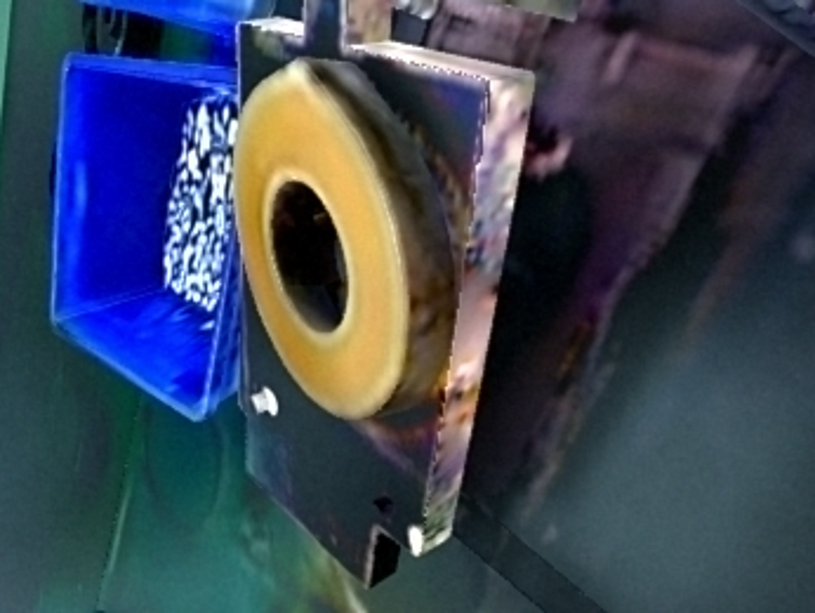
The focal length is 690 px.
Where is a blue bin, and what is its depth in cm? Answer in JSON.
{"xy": [116, 269], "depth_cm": 33.3}
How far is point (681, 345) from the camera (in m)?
0.142
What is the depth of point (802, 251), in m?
0.125
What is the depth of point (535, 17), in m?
0.164
